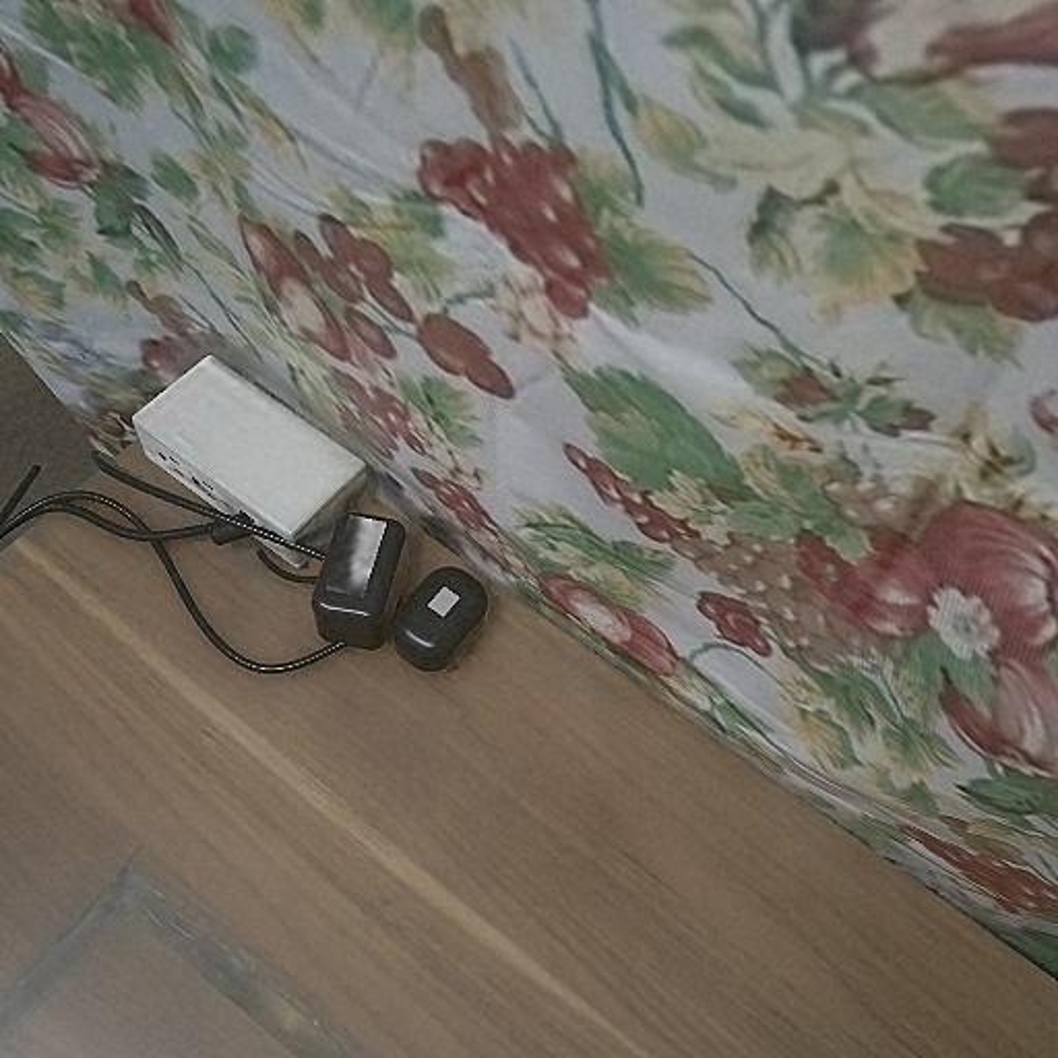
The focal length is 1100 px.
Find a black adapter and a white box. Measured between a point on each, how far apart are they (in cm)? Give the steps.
Black adapter: pixel (447, 594), depth ≈ 66.3 cm
White box: pixel (207, 441), depth ≈ 69.4 cm
Offset in the image plane ≈ 18.1 cm
Depth offset = 69.4 − 66.3 = 3.1 cm
Total distance = √(offset in the image plane² + depth offset²) = √(18.1² + 3.1²) = 18.4 cm
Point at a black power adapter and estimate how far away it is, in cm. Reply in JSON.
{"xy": [350, 620], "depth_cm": 64.2}
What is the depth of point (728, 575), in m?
0.53
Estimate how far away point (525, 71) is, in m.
0.36
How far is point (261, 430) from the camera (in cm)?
70.1
